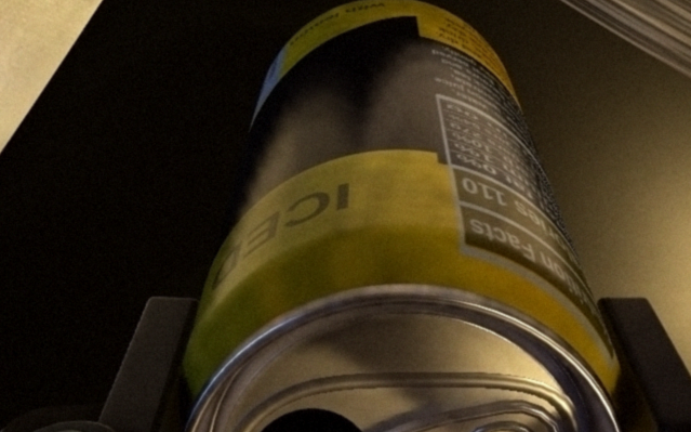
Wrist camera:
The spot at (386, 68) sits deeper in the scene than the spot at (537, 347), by 6.3 cm.
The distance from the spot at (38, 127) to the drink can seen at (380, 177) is 21.2 cm.
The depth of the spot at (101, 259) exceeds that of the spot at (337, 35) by 13.1 cm.
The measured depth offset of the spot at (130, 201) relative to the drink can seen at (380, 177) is 19.8 cm.
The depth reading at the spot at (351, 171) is 15.5 cm.
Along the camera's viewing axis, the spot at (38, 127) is 34.1 cm out.
